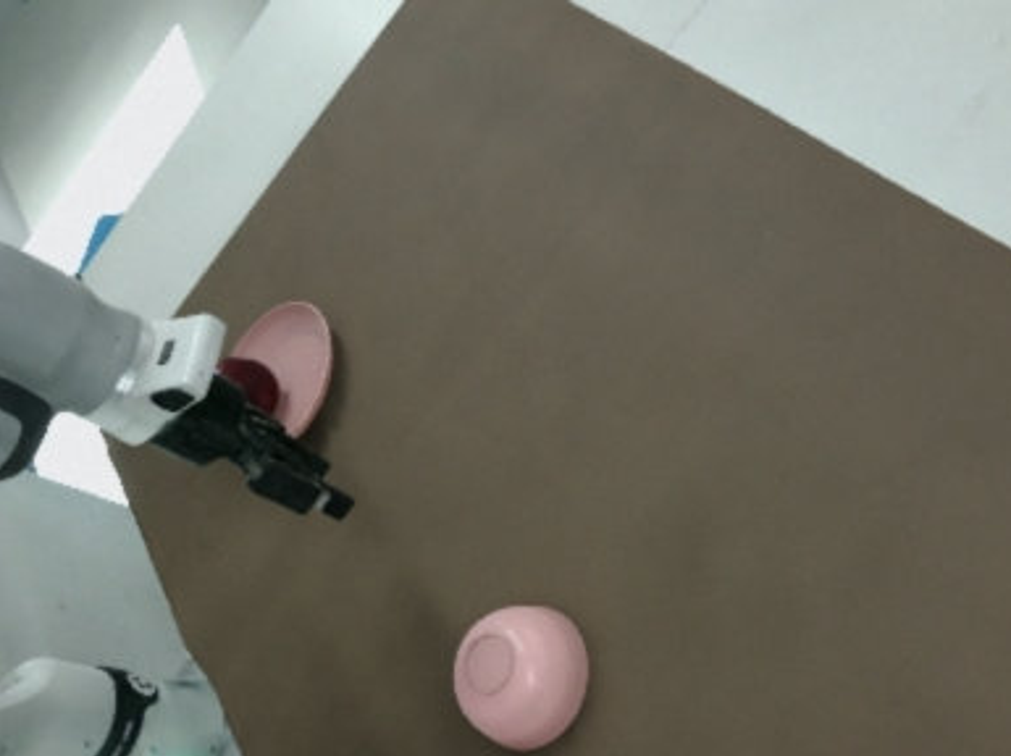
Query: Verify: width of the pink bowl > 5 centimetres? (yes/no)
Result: Yes
